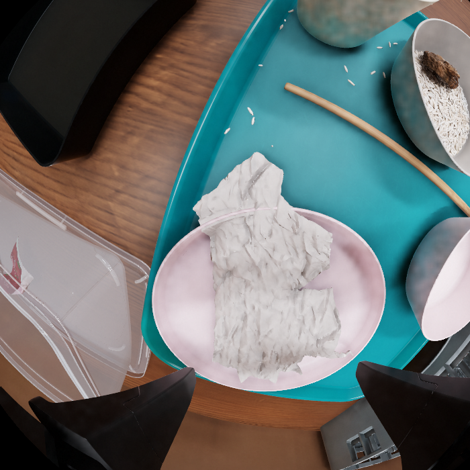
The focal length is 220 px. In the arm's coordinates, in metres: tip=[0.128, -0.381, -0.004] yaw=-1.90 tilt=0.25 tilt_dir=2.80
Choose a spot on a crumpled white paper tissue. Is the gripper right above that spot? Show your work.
Crumpled white paper tissue: pixel (254, 280)
Spot straight below the gripper: (272, 306)
Gap right in the image: about -0.012 m
Gap up in the image: about 0.021 m
Image right, in the arm's axes = (cos(yaw), sin(yaw)) = (cos(-1.90), sin(-1.90)) = (-0.323, -0.946)
Image up, in the arm's axes = (-sin(yaw), cos(yaw)) = (0.946, -0.323)
Move = gap right * image right + gap up * image up = -0.012 * (-0.323, -0.946) + 0.021 * (0.946, -0.323) = (0.024, 0.005) m
Goal = tip + move = (0.128, -0.381) + (0.024, 0.005) = (0.152, -0.376) m
Length of the move = sqrt(0.024^2 + 0.005^2) = 0.025 m
Lined up (within 0.02 m)? 0.025 >= 0.02, so no
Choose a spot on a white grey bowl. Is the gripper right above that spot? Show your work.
White grey bowl: pixel (468, 161)
Spot straight below the gripper: (272, 306)
Gap right in the image: about 0.162 m
Gap up in the image: about 0.117 m
Image right, in the arm's axes = (cos(yaw), sin(yaw)) = (cos(-1.90), sin(-1.90)) = (-0.323, -0.946)
Image up, in the arm's axes = (-sin(yaw), cos(yaw)) = (0.946, -0.323)
Move = gap right * image right + gap up * image up = 0.162 * (-0.323, -0.946) + 0.117 * (0.946, -0.323) = (0.058, -0.191) m
Goal = tip + move = (0.128, -0.381) + (0.058, -0.191) = (0.186, -0.572) m
Length of the move = sqrt(0.058^2 + (-0.191)^2) = 0.200 m
Lined up (within 0.02 m)? 0.200 >= 0.02, so no
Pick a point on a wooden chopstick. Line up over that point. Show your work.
Wooden chopstick: pixel (393, 147)
Spot straight below the gripper: (272, 306)
Gap right in the image: about 0.087 m
Gap up in the image: about 0.116 m
Image right, in the arm's axes = (cos(yaw), sin(yaw)) = (cos(-1.90), sin(-1.90)) = (-0.323, -0.946)
Image up, in the arm's axes = (-sin(yaw), cos(yaw)) = (0.946, -0.323)
Move = gap right * image right + gap up * image up = 0.087 * (-0.323, -0.946) + 0.116 * (0.946, -0.323) = (0.082, -0.120) m
Goal = tip + move = (0.128, -0.381) + (0.082, -0.120) = (0.210, -0.501) m
Length of the move = sqrt(0.082^2 + (-0.120)^2) = 0.145 m
Lined up before the move (within 0.02 m)? 0.145 >= 0.02, so no
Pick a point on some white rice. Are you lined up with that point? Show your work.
White rice: pixel (450, 98)
Spot straight below the gripper: (272, 306)
Gap right in the image: about 0.148 m
Gap up in the image: about 0.169 m
Image right, in the arm's axes = (cos(yaw), sin(yaw)) = (cos(-1.90), sin(-1.90)) = (-0.323, -0.946)
Image up, in the arm's axes = (-sin(yaw), cos(yaw)) = (0.946, -0.323)
Move = gap right * image right + gap up * image up = 0.148 * (-0.323, -0.946) + 0.169 * (0.946, -0.323) = (0.112, -0.195) m
Goal = tip + move = (0.128, -0.381) + (0.112, -0.195) = (0.240, -0.576) m
Length of the move = sqrt(0.112^2 + (-0.195)^2) = 0.225 m
Lined up (within 0.02 m)? 0.225 >= 0.02, so no
